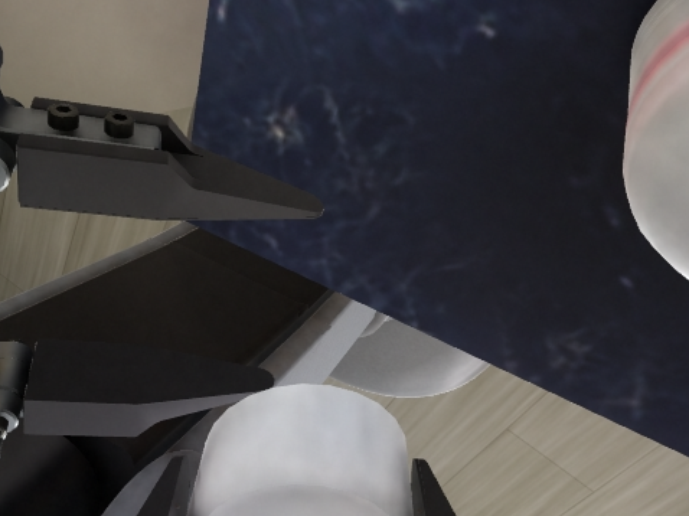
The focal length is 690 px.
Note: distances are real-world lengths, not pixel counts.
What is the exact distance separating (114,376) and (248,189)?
2.46 inches

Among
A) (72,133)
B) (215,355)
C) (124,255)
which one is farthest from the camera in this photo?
(124,255)

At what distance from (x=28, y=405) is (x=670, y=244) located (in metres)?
0.15

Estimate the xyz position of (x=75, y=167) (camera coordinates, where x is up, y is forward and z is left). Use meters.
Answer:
(0.016, 0.122, 0.048)

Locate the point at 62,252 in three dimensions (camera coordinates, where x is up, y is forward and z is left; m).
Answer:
(0.012, 1.617, 0.671)

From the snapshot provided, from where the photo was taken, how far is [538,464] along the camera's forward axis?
1341 millimetres

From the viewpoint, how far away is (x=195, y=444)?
0.44 metres

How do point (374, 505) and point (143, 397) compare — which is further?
point (143, 397)

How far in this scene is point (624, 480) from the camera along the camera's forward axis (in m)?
1.28

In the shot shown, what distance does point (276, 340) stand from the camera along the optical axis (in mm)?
588

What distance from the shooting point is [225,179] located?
0.14 m

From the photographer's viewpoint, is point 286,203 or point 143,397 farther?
point 143,397

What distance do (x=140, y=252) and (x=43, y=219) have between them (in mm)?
1074

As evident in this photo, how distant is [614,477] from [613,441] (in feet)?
0.28

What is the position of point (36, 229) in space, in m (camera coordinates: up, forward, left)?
(0.067, 1.617, 0.732)

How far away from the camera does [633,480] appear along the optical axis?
50.03 inches

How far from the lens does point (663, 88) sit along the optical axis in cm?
17.2

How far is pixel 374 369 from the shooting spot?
1.04 metres

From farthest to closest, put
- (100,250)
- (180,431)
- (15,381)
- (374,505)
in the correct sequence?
(100,250) → (180,431) → (15,381) → (374,505)

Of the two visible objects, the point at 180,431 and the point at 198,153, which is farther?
the point at 180,431

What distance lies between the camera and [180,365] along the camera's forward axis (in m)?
0.18

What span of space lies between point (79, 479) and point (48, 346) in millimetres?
267
